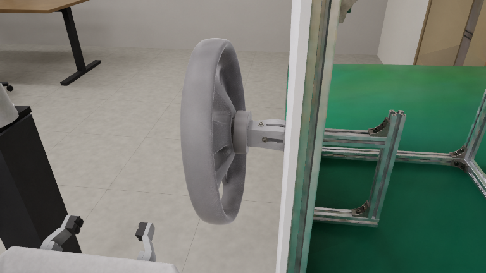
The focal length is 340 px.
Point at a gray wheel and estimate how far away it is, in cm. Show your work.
Pixel: (217, 93)
Opposite edges: (210, 38), (215, 224)
Size in the image = √((215 - 210)² + (224 - 38)²) = 186 px
True size ≈ 25.9 cm
Depth = focal length · true size / size in the image = 340 · 25.9 / 186 = 47.3 cm
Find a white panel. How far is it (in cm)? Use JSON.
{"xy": [293, 110], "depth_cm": 19.2}
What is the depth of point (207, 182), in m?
0.425
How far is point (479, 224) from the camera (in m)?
0.608
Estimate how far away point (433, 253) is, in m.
0.555
